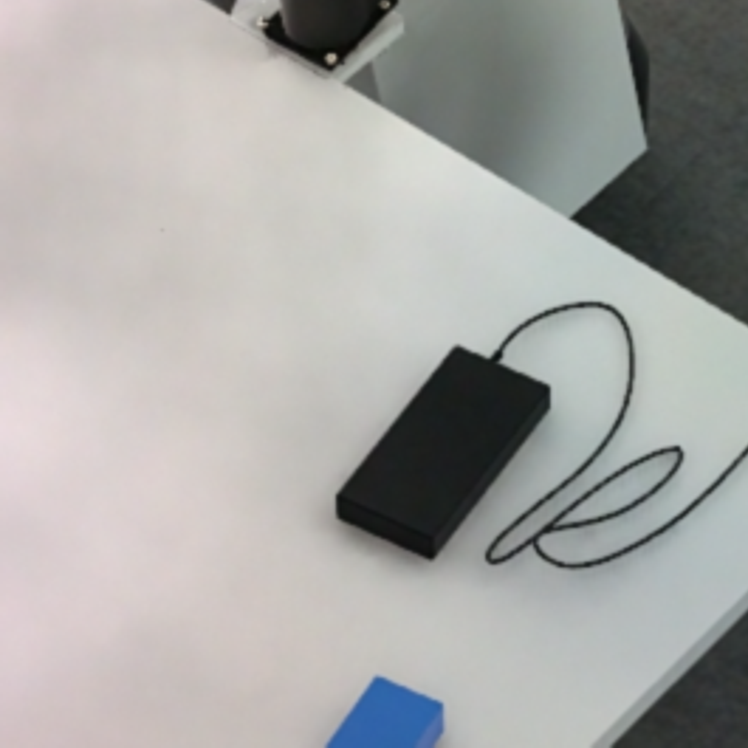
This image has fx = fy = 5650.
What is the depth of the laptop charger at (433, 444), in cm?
458.8
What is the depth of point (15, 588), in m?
4.41
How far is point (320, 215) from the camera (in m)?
4.68
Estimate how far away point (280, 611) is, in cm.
440.4
